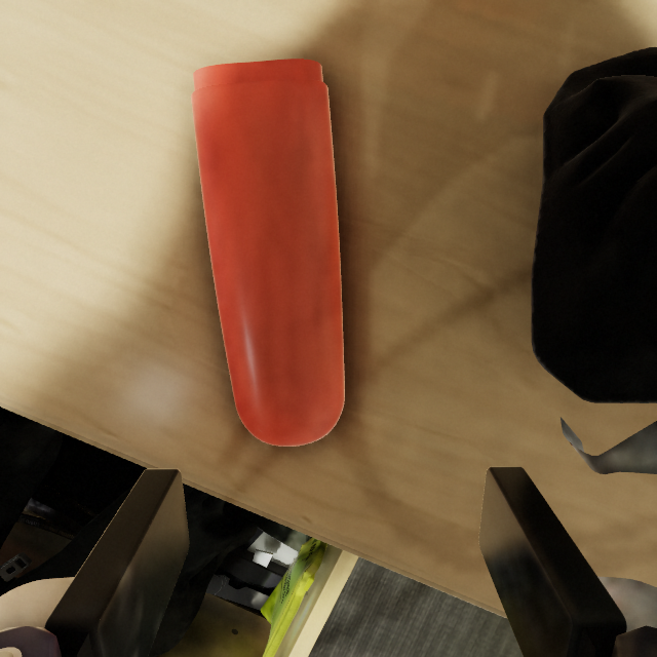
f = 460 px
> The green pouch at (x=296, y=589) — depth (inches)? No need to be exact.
It's roughly 12 inches from the lens.
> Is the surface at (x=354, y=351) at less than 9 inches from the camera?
Yes.
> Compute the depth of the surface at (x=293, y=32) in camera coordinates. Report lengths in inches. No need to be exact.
6 inches from the camera.
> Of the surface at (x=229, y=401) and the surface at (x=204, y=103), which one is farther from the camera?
The surface at (x=229, y=401) is deeper.
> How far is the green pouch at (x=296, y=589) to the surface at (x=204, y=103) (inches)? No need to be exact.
I get 12 inches.
